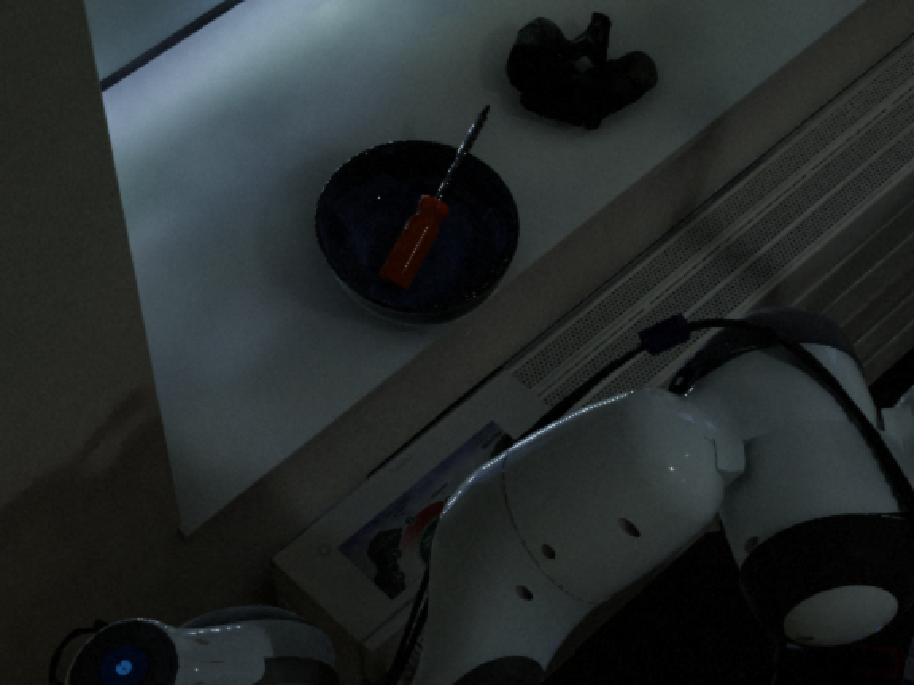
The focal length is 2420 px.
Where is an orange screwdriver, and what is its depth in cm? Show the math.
Position in the image: (404, 269)
Edges: (390, 285), (489, 104)
Apparent span = sqrt((489 - 390)^2 + (285 - 104)^2) = 206 px
Real span: about 19.5 cm
Depth = focal length * real span / apparent span = 2420 * 19.5 / 206 = 229.1 cm
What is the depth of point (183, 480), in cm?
209.2
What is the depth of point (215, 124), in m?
2.333
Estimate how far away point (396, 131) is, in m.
2.332
